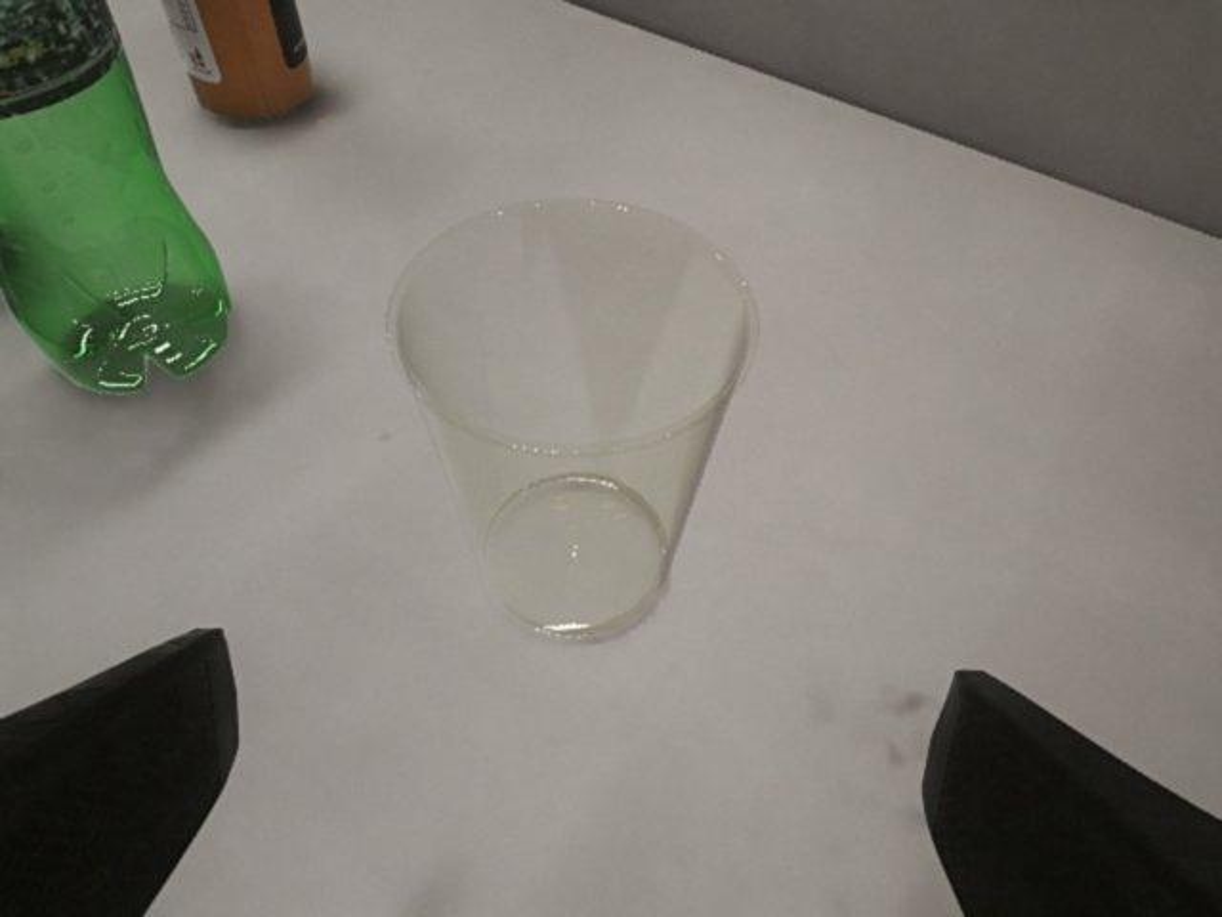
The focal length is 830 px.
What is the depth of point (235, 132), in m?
0.37
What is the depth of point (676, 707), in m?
0.22
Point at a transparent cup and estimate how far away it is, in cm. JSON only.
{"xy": [529, 404], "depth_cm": 23.0}
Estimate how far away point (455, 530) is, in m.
0.25
